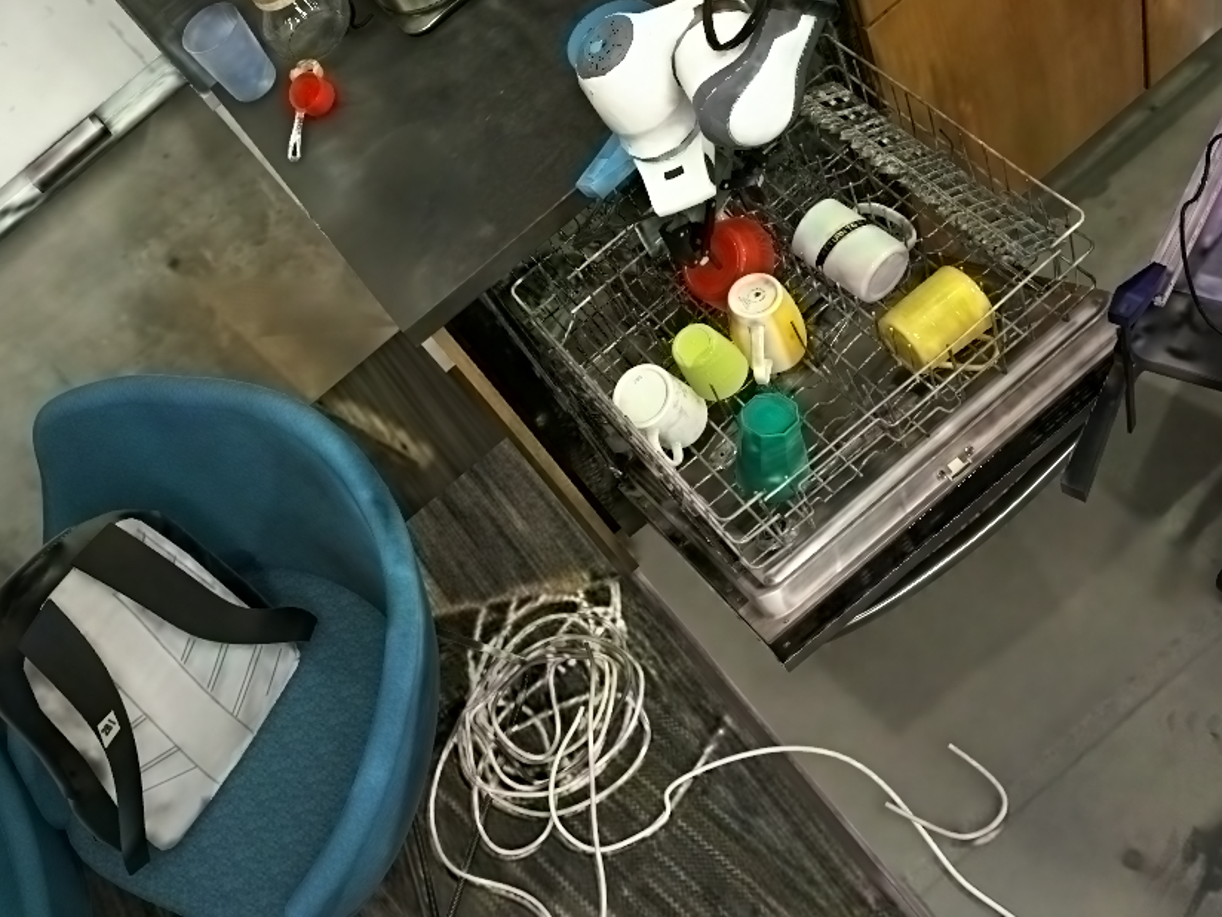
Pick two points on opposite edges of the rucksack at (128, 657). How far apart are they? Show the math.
Real size: about 36.0 cm
Edge pixels: (50, 774), (204, 546)
Apparent size = sqrt((204 - 50)^2 + (774 - 546)^2) = 275 px
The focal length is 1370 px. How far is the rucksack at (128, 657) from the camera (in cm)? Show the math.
Distance from the camera = focal length * real size / apparent size = 1370 * 36.0 / 275 = 179.3 cm
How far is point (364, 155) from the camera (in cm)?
179.4
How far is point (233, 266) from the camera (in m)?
2.44
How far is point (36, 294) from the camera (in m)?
2.26
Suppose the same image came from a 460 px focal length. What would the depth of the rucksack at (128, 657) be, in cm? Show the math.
Distance from the camera = focal length * real size / apparent size = 460 * 36.0 / 275 = 60.2 cm
